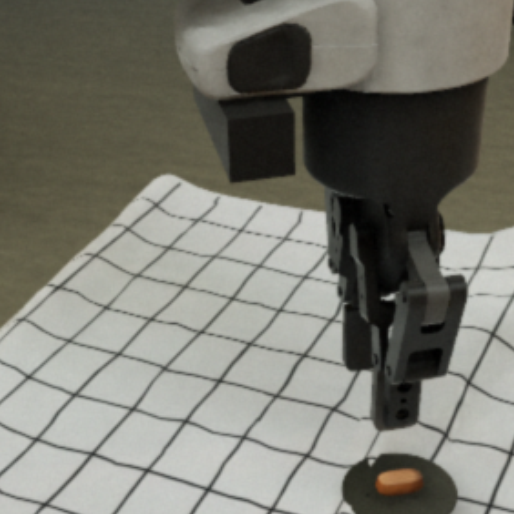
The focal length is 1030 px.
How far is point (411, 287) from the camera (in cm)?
40.5
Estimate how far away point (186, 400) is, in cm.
63.5
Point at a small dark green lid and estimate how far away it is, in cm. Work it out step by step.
Location: (394, 480)
Endpoints: (343, 496), (457, 496)
Apparent size = 457 − 343 = 114 px
Actual size ≈ 5.9 cm
Depth = focal length × actual size / apparent size = 1030 × 5.9 / 114 = 53.3 cm
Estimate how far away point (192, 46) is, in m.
0.378
